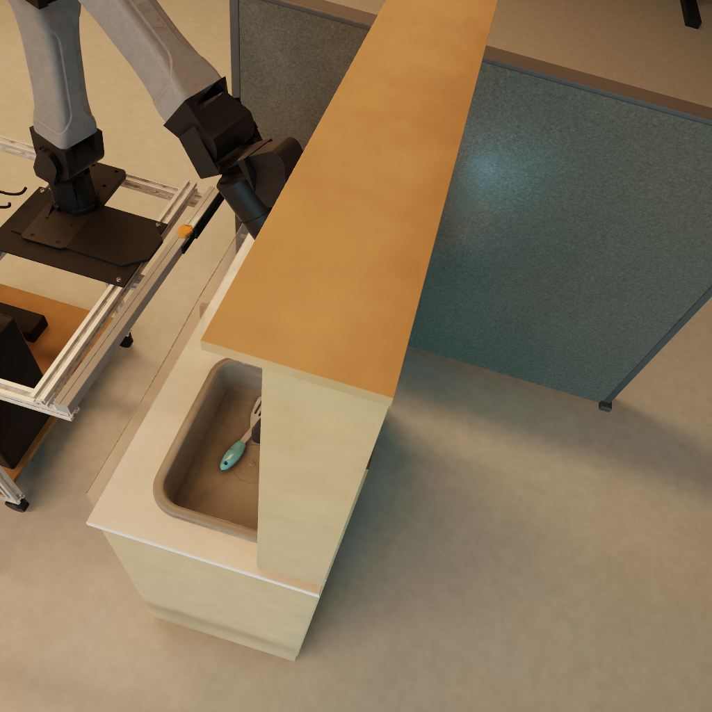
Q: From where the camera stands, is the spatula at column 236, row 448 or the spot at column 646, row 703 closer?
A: the spatula at column 236, row 448
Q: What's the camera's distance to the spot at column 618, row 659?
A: 1188 millimetres
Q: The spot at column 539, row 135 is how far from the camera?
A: 1035 millimetres
